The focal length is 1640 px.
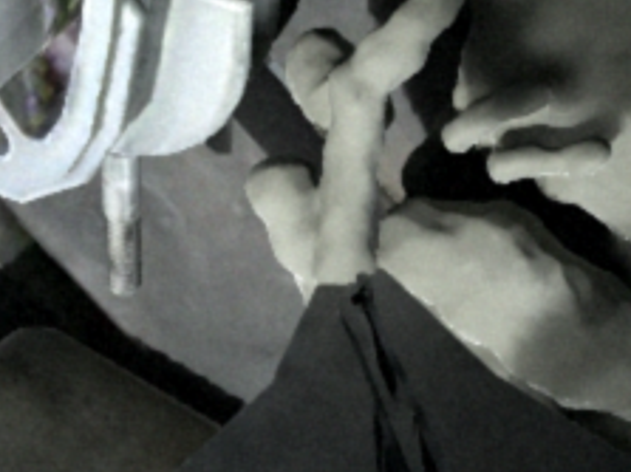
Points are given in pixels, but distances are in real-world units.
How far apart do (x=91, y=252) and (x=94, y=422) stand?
1.45 inches

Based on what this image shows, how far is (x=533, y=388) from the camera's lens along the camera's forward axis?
25.6 centimetres

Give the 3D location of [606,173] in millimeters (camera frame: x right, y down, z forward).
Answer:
(42, -9, 238)

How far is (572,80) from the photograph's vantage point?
232 mm

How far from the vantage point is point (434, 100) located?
0.287 meters

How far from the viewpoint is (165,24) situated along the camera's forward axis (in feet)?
0.754

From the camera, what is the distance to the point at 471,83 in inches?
9.28

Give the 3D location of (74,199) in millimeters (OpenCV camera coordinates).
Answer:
(-51, -8, 348)

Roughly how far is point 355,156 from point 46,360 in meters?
0.154

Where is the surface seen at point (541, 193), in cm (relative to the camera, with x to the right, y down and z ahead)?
(3.4, -0.6, 24.9)

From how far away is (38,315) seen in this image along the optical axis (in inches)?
14.92

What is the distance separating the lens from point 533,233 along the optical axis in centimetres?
23.5

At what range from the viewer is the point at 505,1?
0.230m

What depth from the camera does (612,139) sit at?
0.772 ft
